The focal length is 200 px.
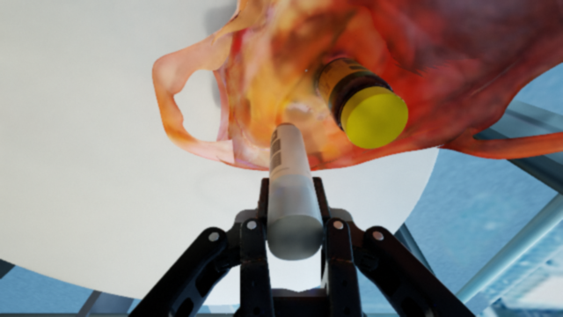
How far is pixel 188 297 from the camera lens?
8.5 centimetres

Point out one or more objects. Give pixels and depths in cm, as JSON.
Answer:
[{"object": "white cylindrical container", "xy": [285, 174], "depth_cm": 12.3}, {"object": "dark bottle", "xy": [343, 79], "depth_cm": 15.2}]

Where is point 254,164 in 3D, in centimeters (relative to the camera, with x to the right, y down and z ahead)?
(-3.3, 0.7, 24.2)

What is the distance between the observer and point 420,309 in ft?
0.293

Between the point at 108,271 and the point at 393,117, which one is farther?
the point at 108,271

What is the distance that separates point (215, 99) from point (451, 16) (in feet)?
0.723

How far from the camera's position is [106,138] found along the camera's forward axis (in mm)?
263

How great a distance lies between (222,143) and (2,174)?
0.390 meters

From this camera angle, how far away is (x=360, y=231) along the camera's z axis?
0.106 metres

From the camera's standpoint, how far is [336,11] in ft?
0.597

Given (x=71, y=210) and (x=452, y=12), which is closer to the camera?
(x=452, y=12)

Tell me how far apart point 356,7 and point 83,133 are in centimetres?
35.4

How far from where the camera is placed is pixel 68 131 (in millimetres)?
258

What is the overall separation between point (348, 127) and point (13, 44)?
1.110ft

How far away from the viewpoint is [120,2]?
0.180m

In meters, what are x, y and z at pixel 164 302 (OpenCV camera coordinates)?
(-0.044, 0.055, 0.075)

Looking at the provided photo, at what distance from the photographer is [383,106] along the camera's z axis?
0.122 m

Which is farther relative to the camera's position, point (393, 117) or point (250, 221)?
point (393, 117)
